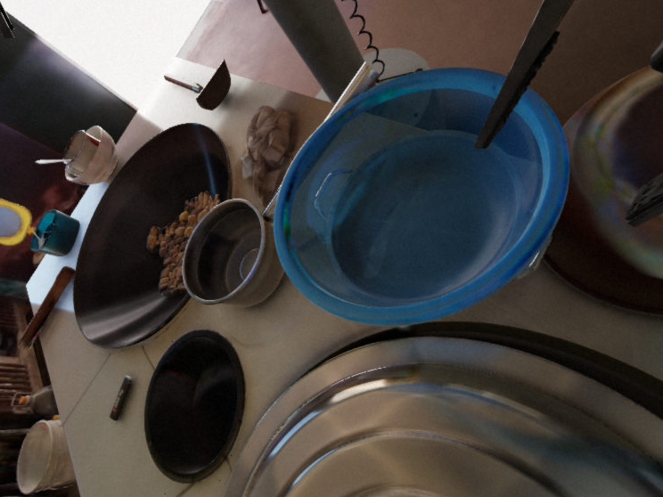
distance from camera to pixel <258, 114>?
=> Approximately 68.8 centimeters.
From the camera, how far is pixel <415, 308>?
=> Approximately 28.1 centimeters.
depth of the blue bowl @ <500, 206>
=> Approximately 37.8 centimeters.
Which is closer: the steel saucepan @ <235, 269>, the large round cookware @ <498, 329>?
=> The large round cookware.
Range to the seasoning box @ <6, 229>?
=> Approximately 94.7 centimeters.
